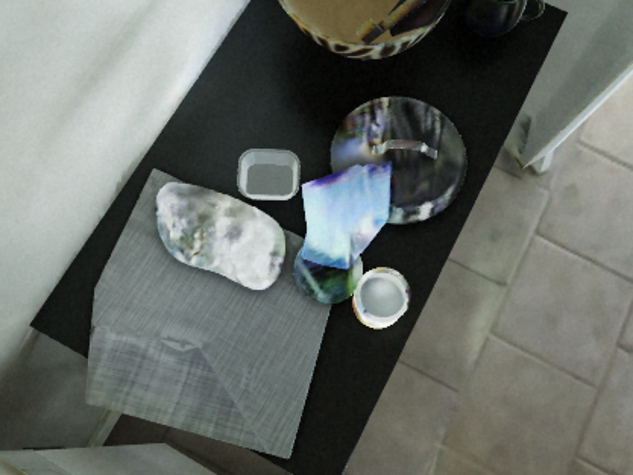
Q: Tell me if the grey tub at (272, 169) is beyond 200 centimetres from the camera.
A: Nope
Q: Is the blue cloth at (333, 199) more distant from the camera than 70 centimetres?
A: Yep
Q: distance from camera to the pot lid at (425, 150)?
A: Measured from the camera, the pot lid at (425, 150) is 103.9 centimetres away.
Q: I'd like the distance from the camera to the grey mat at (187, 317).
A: In this image, the depth of the grey mat at (187, 317) is roughly 101.7 centimetres.
